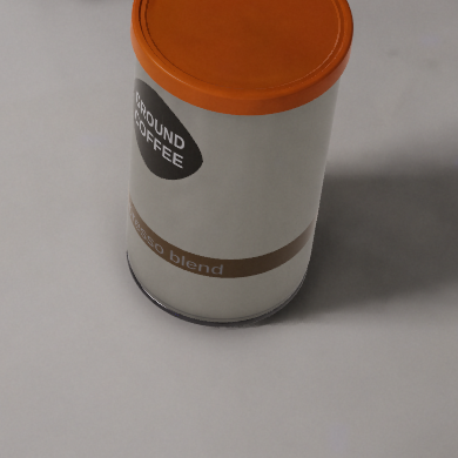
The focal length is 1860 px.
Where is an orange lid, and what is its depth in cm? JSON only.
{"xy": [273, 35], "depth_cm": 63.0}
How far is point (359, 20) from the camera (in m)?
0.824
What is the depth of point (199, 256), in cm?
67.5
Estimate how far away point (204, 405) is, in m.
0.682
